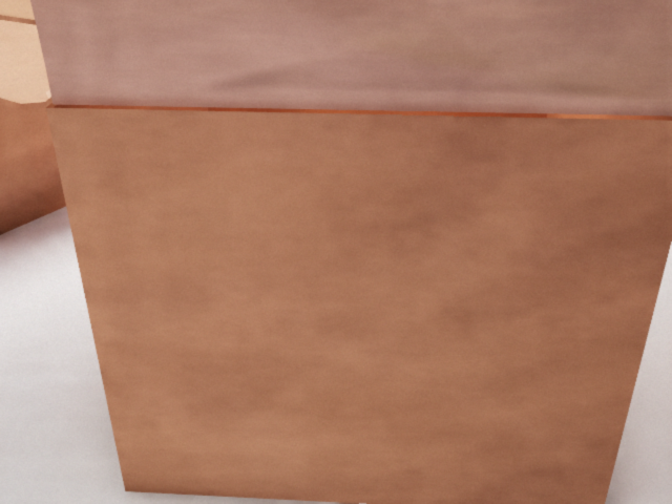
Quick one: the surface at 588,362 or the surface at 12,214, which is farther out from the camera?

Probably the surface at 12,214.

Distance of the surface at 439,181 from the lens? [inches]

Approximately 4.4 inches.

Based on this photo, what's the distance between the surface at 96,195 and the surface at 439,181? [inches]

My estimate is 2.1 inches.

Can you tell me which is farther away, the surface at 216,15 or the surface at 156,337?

That would be the surface at 156,337.

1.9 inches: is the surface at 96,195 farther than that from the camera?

yes

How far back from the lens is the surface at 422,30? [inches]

I'd estimate 3.9 inches.

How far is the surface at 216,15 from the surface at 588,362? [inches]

About 3.3 inches, straight-line.

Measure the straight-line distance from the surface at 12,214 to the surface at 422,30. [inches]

I'd say 7.5 inches.

